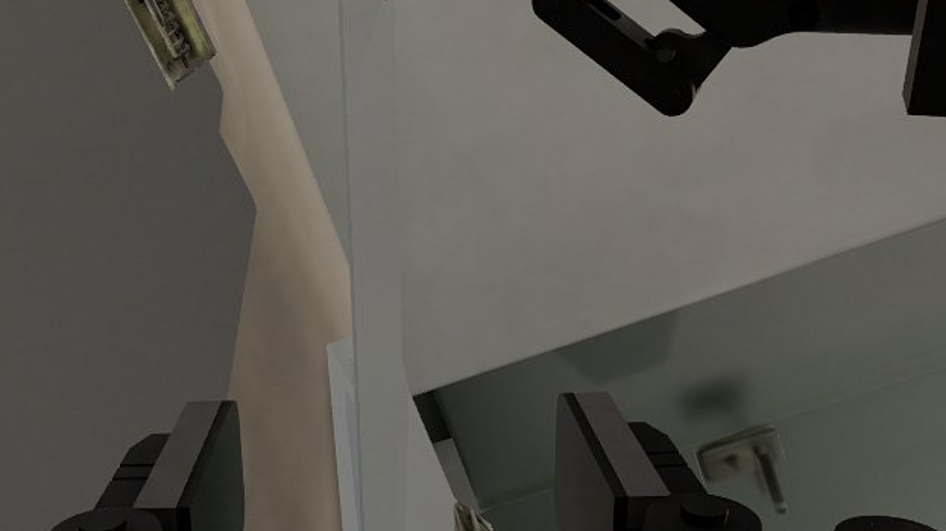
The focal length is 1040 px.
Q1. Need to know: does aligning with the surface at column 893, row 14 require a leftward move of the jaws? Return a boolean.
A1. false

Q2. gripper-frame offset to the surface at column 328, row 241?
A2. 1.3 inches left, 2.5 inches down and 17.0 inches forward

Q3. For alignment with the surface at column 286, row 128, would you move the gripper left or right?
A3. left

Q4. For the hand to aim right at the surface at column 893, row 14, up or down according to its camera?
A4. up

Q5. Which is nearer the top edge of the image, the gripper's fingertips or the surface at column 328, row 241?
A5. the surface at column 328, row 241

